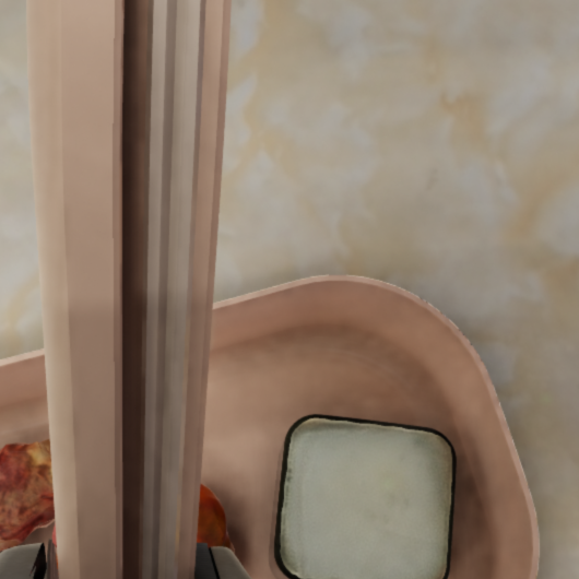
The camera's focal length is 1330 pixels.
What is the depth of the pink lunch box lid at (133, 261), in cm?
9.0
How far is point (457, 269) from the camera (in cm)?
36.9
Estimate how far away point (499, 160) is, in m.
0.379
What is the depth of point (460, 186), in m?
0.377
